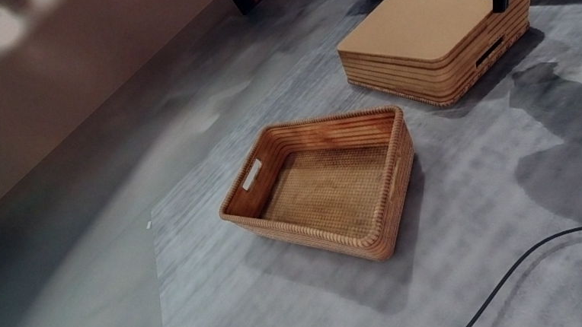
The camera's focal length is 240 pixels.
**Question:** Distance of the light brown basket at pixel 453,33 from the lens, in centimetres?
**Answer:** 50.6 centimetres from the camera.

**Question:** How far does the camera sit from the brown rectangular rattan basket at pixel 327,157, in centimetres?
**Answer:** It's roughly 67.2 centimetres from the lens.

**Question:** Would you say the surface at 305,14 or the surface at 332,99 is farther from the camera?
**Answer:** That would be the surface at 305,14.

